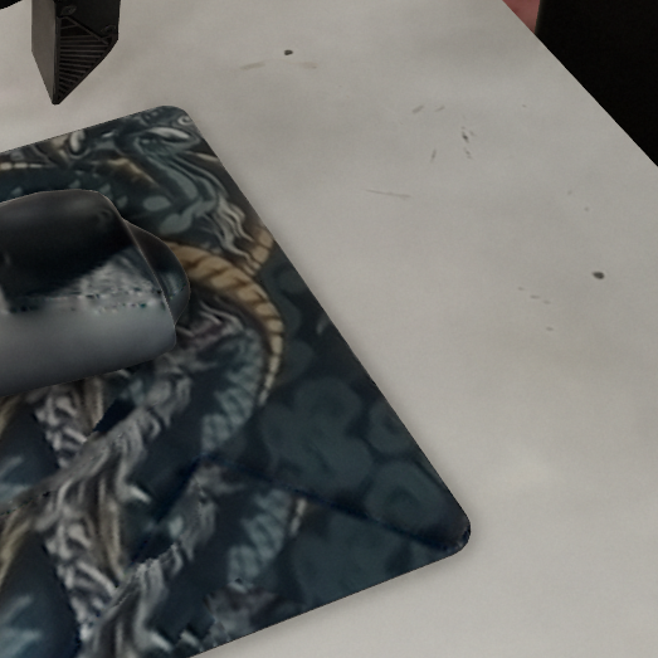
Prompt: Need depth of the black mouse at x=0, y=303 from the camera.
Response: Around 37.4 centimetres.

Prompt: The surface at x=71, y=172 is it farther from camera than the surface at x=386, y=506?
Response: Yep.

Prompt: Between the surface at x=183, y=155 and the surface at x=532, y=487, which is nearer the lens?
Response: The surface at x=532, y=487.

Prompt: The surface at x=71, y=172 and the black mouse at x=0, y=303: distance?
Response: Around 10.7 centimetres.

